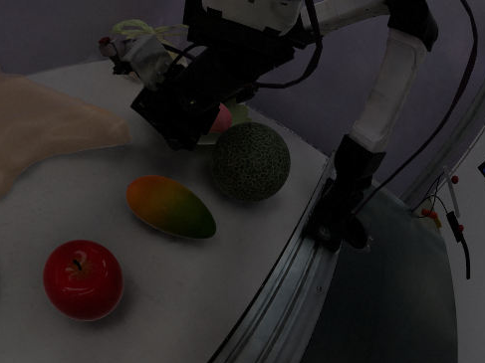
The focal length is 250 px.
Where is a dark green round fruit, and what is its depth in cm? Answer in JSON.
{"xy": [253, 161], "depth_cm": 33.5}
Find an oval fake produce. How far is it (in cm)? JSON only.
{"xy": [158, 205], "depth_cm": 28.2}
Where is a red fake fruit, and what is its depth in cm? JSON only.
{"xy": [84, 290], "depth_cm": 17.1}
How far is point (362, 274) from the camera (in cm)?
35.8
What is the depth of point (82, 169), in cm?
34.8
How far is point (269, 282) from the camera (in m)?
0.308
